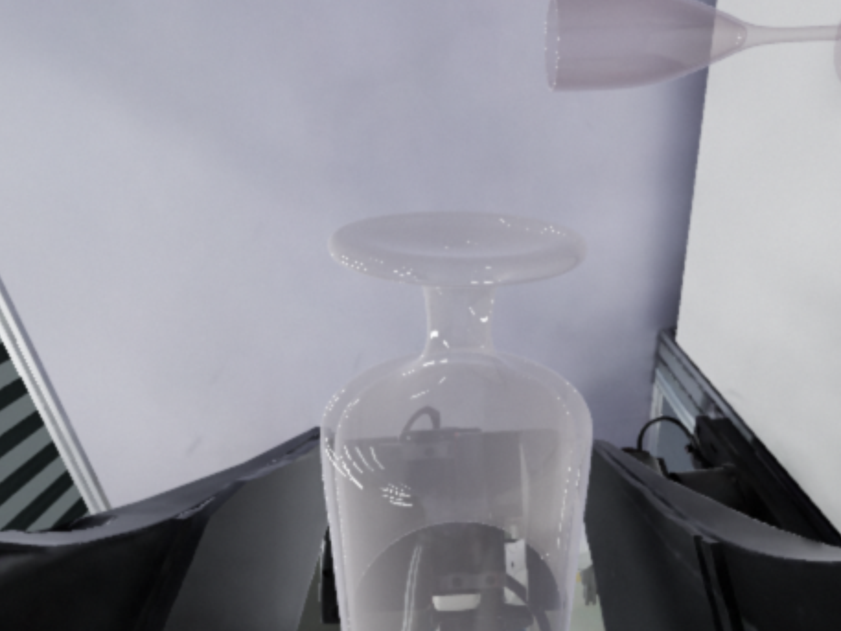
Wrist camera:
Prompt: Lateral offset, tool tip to the clear champagne flute at pixel (604,37) (cm)?
Response: 7.3 cm right

Prompt: If the end effector travels 43 cm straight along where it's pointed, does it stop short of the clear champagne flute at pixel (604,37)? Reply YES or NO.
Response: NO

